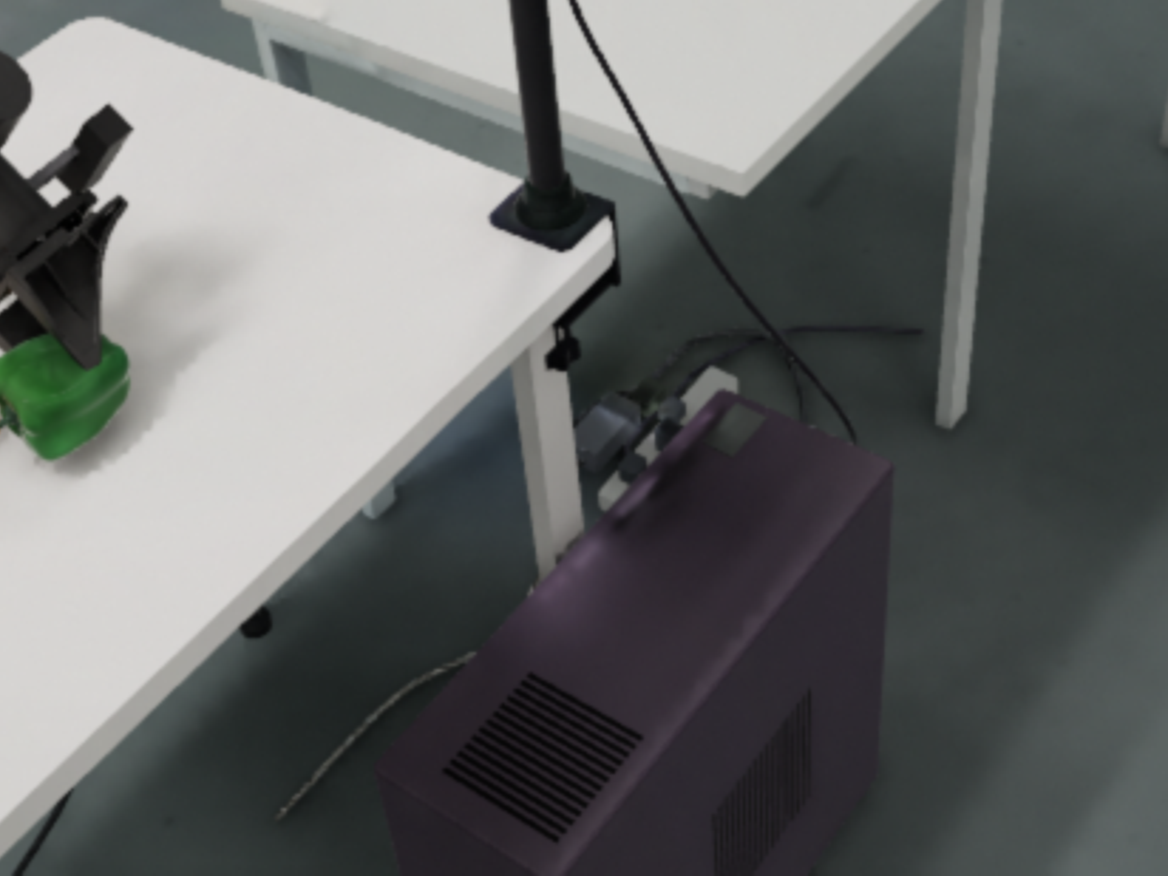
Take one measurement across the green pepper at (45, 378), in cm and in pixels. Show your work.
Real span: about 8.0 cm
Edges: (14, 347), (98, 431)
Span in pixels = sqrt((98 - 14)^2 + (431 - 347)^2) = 119 px
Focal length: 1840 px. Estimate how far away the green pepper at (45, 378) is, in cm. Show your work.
Distance from the camera = focal length * real span / span in pixels = 1840 * 8.0 / 119 = 123.7 cm
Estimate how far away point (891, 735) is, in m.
1.942
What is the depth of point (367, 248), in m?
1.382
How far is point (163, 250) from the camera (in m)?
1.413
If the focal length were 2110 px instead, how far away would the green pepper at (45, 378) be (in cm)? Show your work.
Distance from the camera = focal length * real span / span in pixels = 2110 * 8.0 / 119 = 141.8 cm
